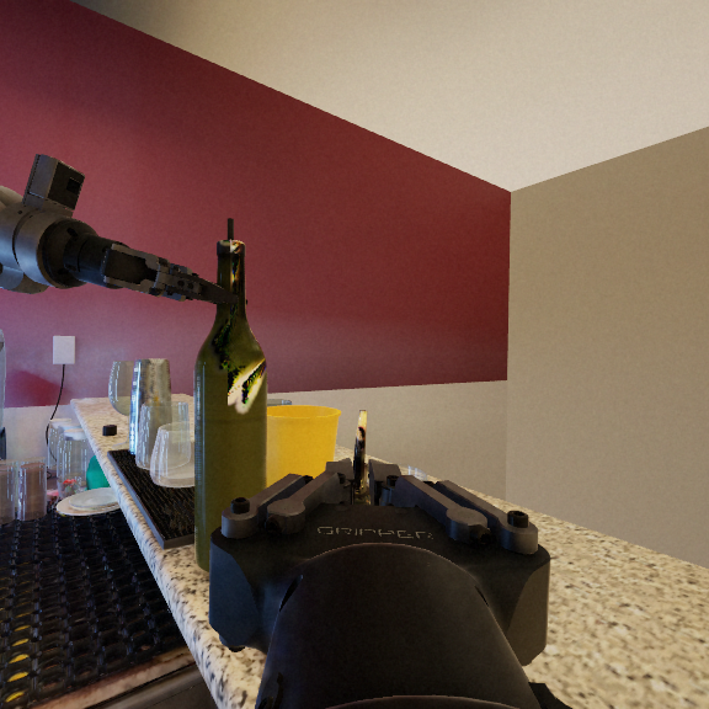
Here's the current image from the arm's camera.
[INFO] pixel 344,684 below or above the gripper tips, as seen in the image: below
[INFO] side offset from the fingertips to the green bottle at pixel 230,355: 4in left
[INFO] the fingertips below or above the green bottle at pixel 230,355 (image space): below
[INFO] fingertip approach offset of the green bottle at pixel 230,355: 5in
